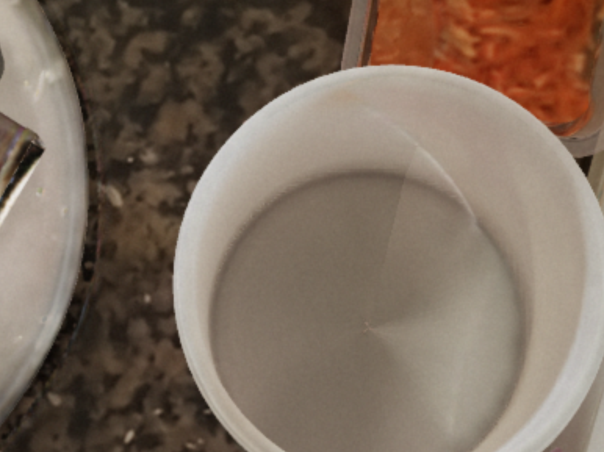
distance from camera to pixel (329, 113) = 1.09 m
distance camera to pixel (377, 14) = 1.22 m
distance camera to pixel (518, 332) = 1.21 m
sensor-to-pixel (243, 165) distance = 1.08 m
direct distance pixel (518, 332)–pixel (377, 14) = 0.17 m
